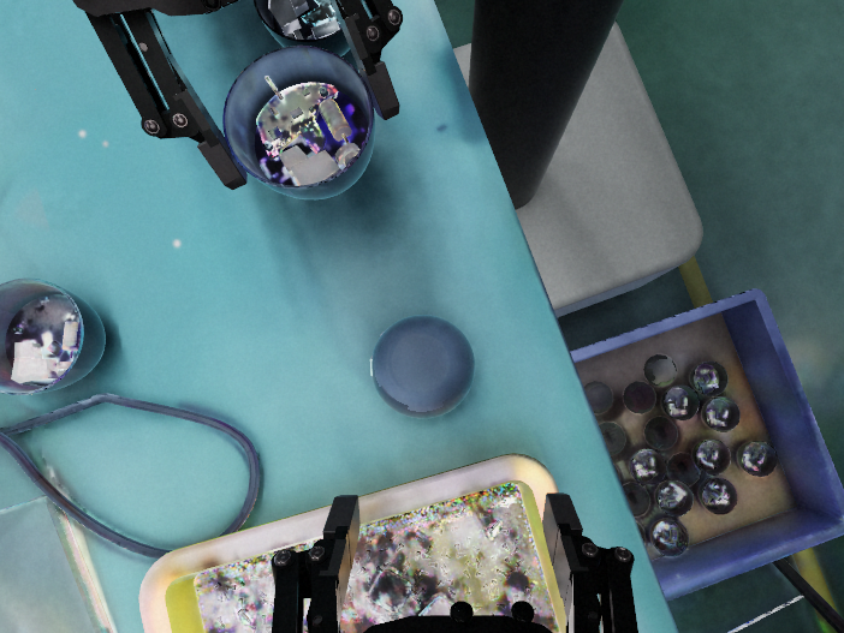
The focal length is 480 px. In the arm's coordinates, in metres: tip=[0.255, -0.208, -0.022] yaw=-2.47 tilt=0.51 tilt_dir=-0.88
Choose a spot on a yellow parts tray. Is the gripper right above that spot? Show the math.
Yellow parts tray: pixel (162, 622)
Spot straight below the gripper: (450, 474)
Gap right in the picture: about -0.146 m
Gap up in the picture: about -0.073 m
Picture right, in the arm's axes = (cos(yaw), sin(yaw)) = (cos(-2.47), sin(-2.47)) = (-0.783, -0.622)
Picture up, in the arm's axes = (-sin(yaw), cos(yaw)) = (0.622, -0.783)
Move = gap right * picture right + gap up * picture up = -0.146 * (-0.783, -0.622) + (-0.073) * (0.622, -0.783) = (0.069, 0.148) m
Target = tip + move = (0.255, -0.208) + (0.069, 0.148) = (0.324, -0.060) m
Distance to move = sqrt(0.069^2 + 0.148^2) = 0.163 m
Lined up (within 0.02 m)? 0.163 >= 0.02, so no
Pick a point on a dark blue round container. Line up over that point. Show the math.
Dark blue round container: pixel (280, 97)
Spot straight below the gripper: (450, 474)
Gap right in the picture: about -0.075 m
Gap up in the picture: about 0.173 m
Picture right, in the arm's axes = (cos(yaw), sin(yaw)) = (cos(-2.47), sin(-2.47)) = (-0.783, -0.622)
Picture up, in the arm's axes = (-sin(yaw), cos(yaw)) = (0.622, -0.783)
Move = gap right * picture right + gap up * picture up = -0.075 * (-0.783, -0.622) + 0.173 * (0.622, -0.783) = (0.166, -0.089) m
Target = tip + move = (0.255, -0.208) + (0.166, -0.089) = (0.421, -0.297) m
Distance to move = sqrt(0.166^2 + (-0.089)^2) = 0.188 m
Lined up already (within 0.02 m)? 0.188 >= 0.02, so no
